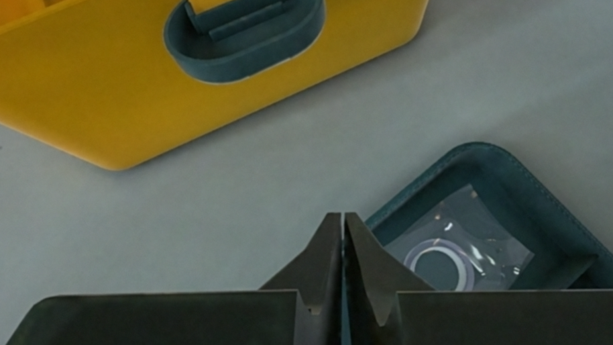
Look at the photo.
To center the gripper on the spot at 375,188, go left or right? I'm going with right.
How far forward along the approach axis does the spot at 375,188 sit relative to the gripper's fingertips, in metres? About 0.062 metres along the axis.
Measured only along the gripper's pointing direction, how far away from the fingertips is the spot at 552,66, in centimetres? 12.6 centimetres or so.
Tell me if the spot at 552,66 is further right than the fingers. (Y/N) Y.
